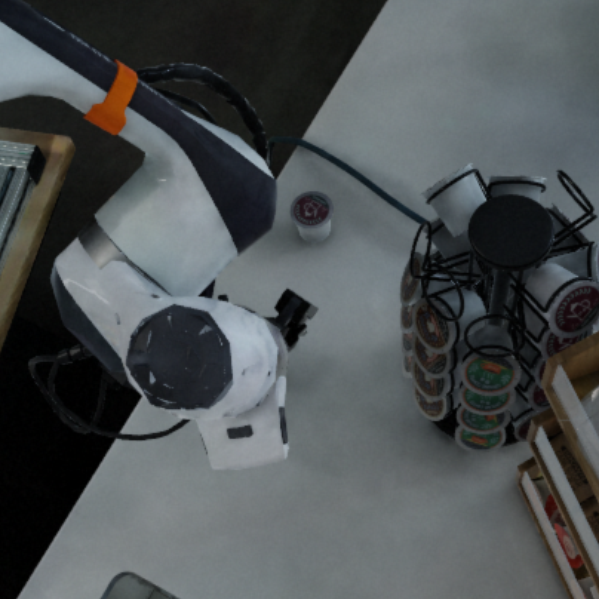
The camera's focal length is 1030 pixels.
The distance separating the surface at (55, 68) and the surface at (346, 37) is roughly 1.884 metres.
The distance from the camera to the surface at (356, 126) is 1.293 metres.
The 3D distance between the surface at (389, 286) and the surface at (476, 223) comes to 0.367 metres.
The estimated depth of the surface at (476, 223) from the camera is 0.828 metres.
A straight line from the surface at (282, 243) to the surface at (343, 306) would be 0.111 metres long.
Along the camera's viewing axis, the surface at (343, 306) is 1.186 metres out.
